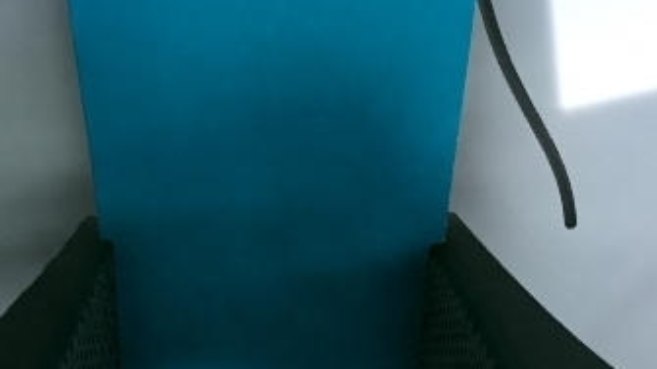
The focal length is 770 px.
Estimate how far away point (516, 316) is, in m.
0.088
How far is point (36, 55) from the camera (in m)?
0.119
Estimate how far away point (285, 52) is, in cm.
9.4
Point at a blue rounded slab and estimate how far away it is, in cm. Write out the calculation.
Position in the image: (228, 183)
Edge pixels: (94, 182), (450, 182)
Size in pixels = 450 − 94 = 356 px
Physical size ≈ 4.7 cm
Depth = focal length × physical size ÷ size in pixels = 770 × 4.7 ÷ 356 = 10.2 cm
